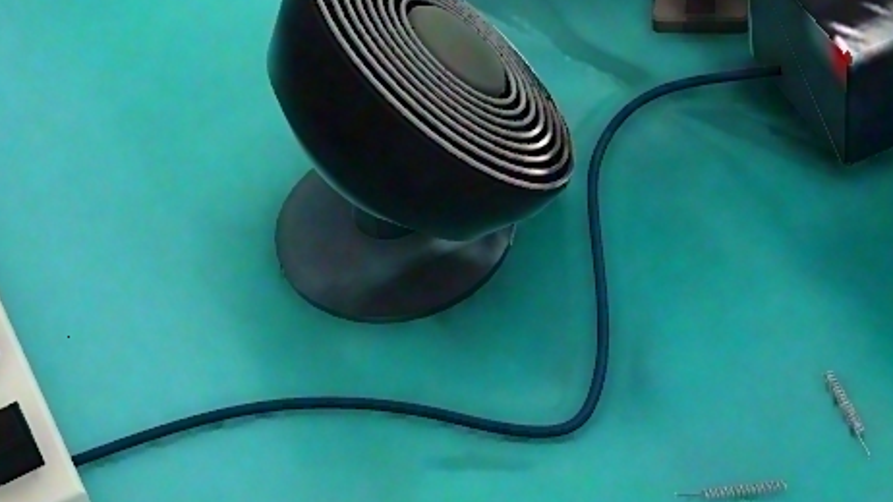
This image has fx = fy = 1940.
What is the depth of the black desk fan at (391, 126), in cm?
107.6
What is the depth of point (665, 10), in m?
1.180
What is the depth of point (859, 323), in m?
1.014
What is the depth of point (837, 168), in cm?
109.1
